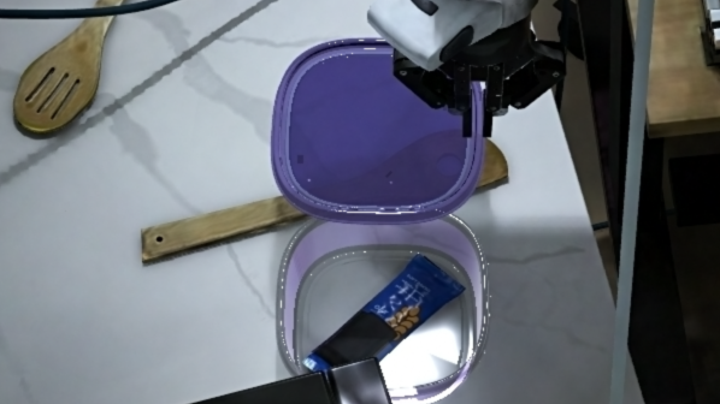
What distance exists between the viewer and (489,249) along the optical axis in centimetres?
209.2

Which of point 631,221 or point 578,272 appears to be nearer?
point 631,221

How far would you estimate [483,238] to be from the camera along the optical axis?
2.098 metres

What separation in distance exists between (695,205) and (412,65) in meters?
1.146

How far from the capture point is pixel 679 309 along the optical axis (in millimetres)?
2958

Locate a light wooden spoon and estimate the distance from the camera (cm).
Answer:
(75, 63), 220.4 cm

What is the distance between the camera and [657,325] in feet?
9.670

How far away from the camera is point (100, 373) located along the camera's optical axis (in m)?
2.048

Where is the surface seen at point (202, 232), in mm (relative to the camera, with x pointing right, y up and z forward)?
(-126, -25, 2106)

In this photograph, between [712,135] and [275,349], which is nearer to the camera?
[275,349]

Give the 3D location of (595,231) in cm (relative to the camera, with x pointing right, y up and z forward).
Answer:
(28.5, -3.6, 317.2)

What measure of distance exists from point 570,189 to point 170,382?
360mm

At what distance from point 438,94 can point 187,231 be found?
26.1 centimetres

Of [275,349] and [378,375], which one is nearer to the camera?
[378,375]

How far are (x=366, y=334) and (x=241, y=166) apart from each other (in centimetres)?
19.9

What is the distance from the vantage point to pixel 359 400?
5.417ft

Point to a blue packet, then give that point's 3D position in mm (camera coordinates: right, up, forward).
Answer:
(415, 284), at (44, -65, 2060)

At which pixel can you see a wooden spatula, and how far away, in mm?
(257, 213), 2113 mm

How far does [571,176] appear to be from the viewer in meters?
2.127

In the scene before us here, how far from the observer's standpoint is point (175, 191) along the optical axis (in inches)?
84.10
